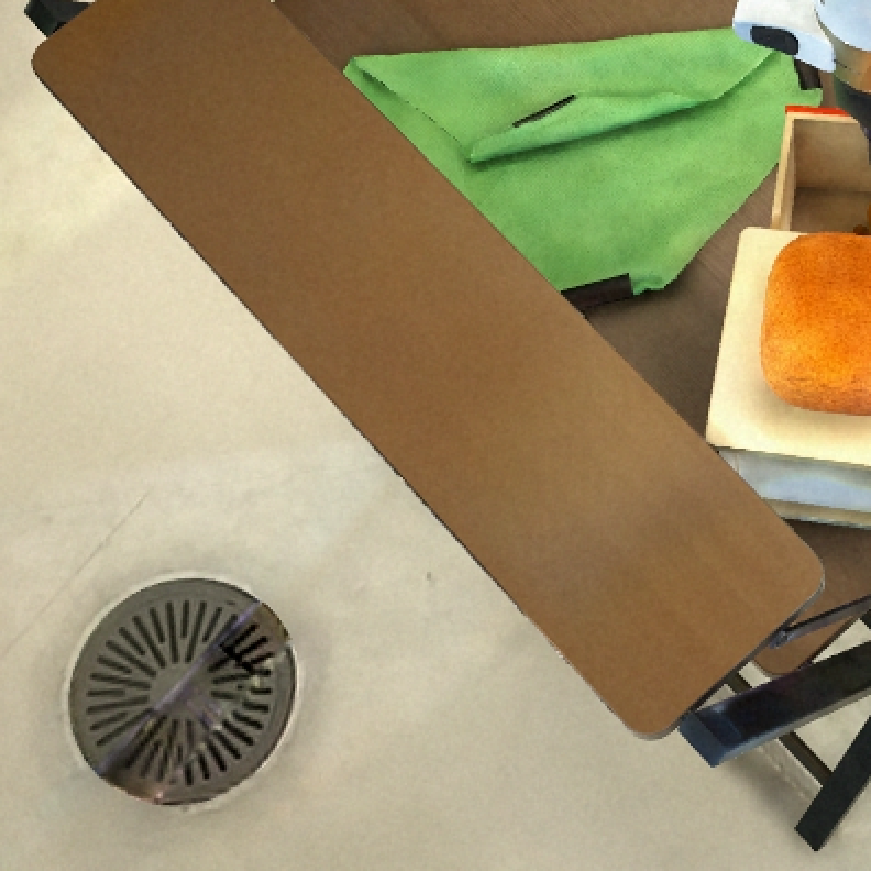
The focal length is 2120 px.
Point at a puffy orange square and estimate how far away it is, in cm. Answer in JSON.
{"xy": [823, 295], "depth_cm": 123.6}
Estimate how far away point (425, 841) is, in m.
2.04
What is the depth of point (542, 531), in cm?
125.3
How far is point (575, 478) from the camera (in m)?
1.26
